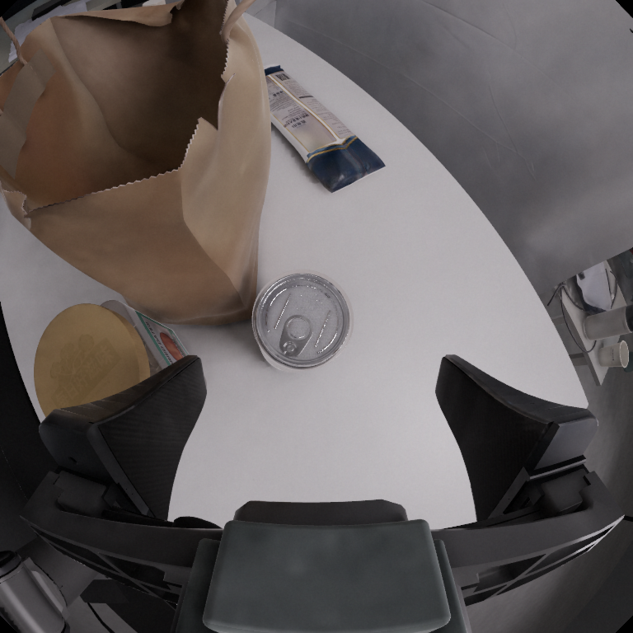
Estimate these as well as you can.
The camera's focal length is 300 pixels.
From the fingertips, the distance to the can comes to 8.4 centimeters.
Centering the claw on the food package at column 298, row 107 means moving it 3.1 centimeters to the left and 21.5 centimeters up.
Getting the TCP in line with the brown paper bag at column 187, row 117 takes 14.6 centimeters to the left and 17.5 centimeters up.
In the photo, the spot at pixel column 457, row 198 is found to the right of the gripper.
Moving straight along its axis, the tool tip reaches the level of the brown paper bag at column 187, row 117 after 21.5 centimeters.
